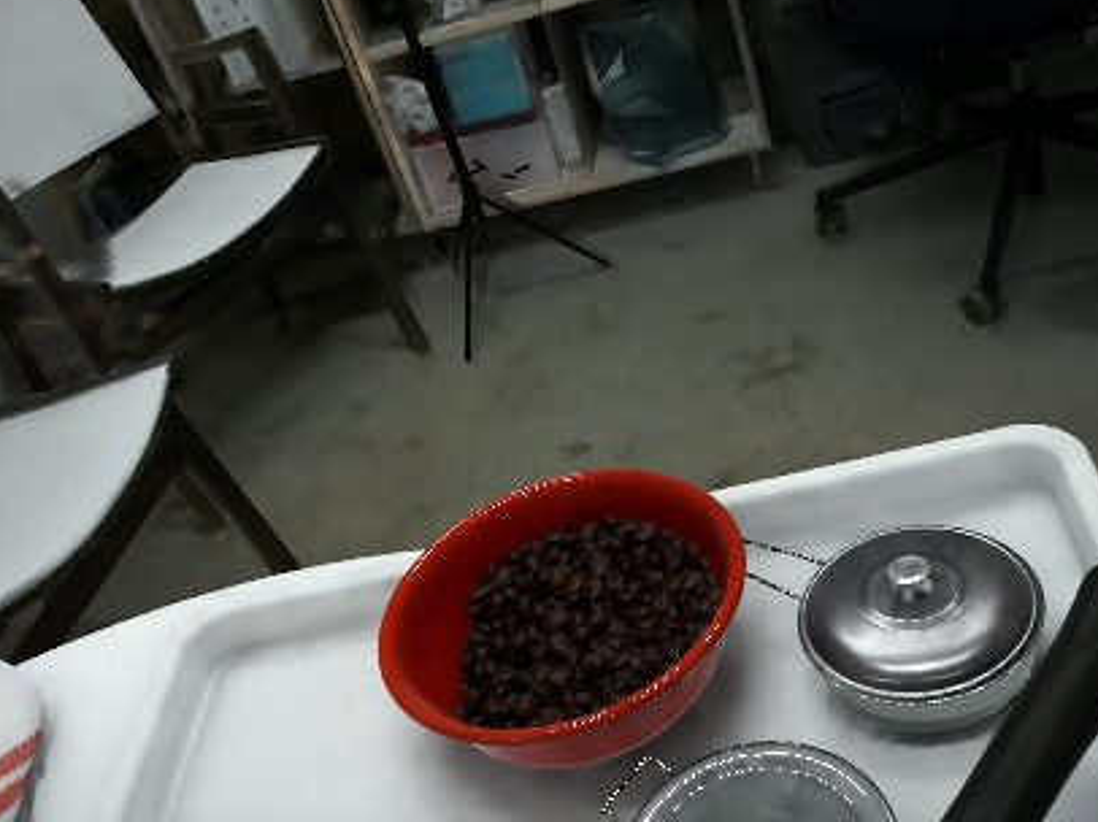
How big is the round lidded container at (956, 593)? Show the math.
Actual size ≈ 9.6 cm
Edge pixels: (797, 612), (1038, 612)
Size in pixels = 1038 − 797 = 241 px
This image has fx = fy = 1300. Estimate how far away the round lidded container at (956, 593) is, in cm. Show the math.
Distance = focal length × actual size / size in pixels = 1300 × 9.6 / 241 = 51.8 cm
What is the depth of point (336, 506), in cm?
206.5
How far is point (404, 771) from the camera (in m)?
0.569
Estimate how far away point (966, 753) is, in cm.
49.8
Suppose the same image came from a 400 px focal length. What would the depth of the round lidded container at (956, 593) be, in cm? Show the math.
Distance = focal length × actual size / size in pixels = 400 × 9.6 / 241 = 15.9 cm
